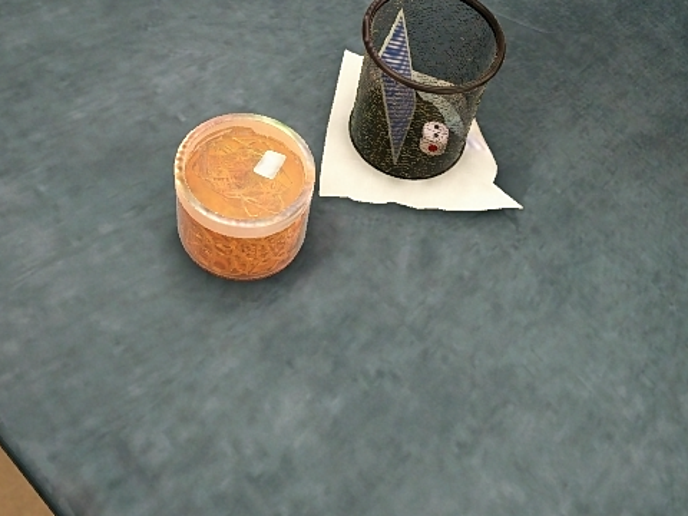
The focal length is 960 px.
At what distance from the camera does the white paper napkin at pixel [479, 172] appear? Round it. Looks like 26 inches.
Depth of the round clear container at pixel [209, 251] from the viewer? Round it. I'd say 22 inches.
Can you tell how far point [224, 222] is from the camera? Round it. 21 inches from the camera.
